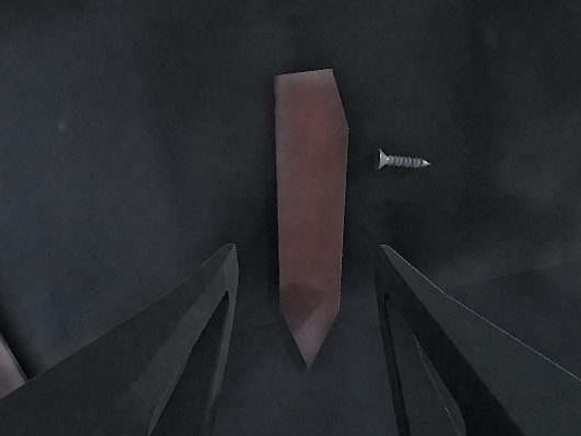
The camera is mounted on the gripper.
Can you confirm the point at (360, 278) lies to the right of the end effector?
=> yes
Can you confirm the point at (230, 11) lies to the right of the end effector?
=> no
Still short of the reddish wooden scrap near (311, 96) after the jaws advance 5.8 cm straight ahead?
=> no
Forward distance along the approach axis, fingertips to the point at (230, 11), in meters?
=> 0.044 m
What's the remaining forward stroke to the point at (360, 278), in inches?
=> 0.3 in
